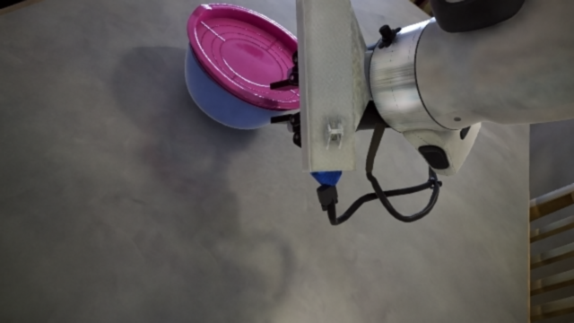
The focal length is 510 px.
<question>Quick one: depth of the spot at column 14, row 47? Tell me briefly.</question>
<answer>54.6 centimeters, roughly.</answer>
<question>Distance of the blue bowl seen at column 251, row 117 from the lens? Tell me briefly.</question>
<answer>It's 58.5 centimeters away.</answer>
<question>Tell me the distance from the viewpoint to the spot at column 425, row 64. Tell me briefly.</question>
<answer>Around 36.1 centimeters.</answer>
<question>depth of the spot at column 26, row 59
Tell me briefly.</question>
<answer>About 54.3 centimeters from the camera.</answer>
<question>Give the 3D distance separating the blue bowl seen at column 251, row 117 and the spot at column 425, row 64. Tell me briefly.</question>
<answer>About 26.4 centimeters apart.</answer>
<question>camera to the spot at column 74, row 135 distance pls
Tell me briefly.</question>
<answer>51.2 centimeters, roughly.</answer>
